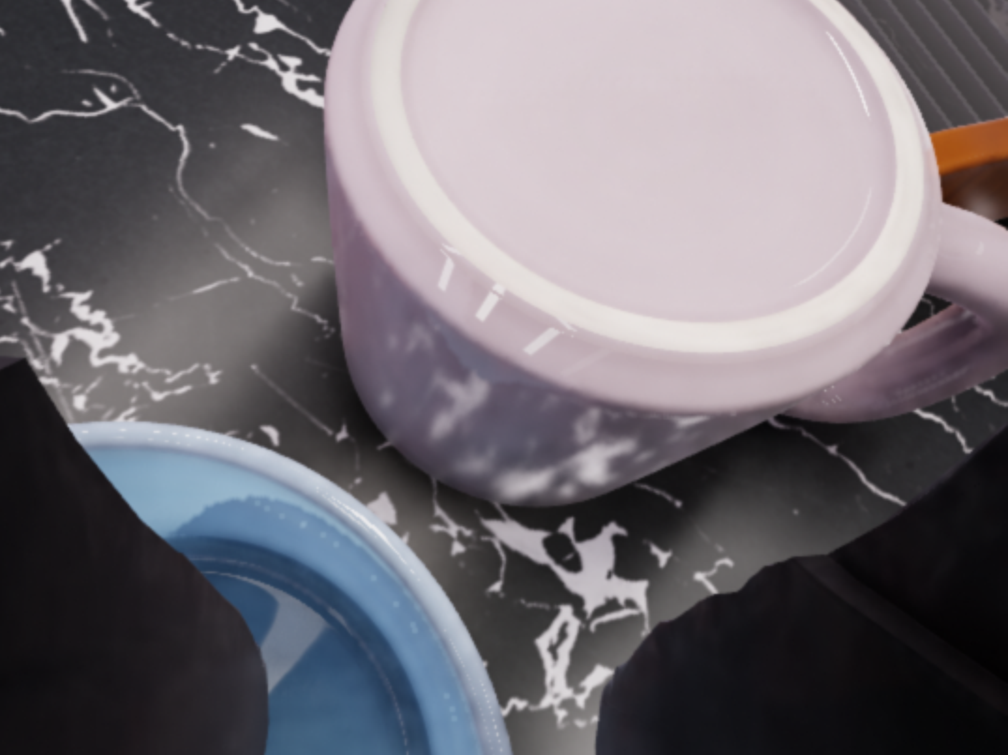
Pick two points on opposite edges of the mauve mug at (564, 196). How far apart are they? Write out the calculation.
Real size ≈ 9.9 cm
Edge pixels: (333, 259), (914, 102)
Apparent size = √((914 - 333)² + (259 - 102)²) = 602 px
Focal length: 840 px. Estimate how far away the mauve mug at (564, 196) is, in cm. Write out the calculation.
Depth = focal length × real size / apparent size = 840 × 9.9 / 602 = 13.8 cm
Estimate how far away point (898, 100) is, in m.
0.139
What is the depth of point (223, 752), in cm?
7.7
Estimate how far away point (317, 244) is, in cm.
21.6
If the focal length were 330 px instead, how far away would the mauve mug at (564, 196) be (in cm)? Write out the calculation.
Depth = focal length × real size / apparent size = 330 × 9.9 / 602 = 5.4 cm
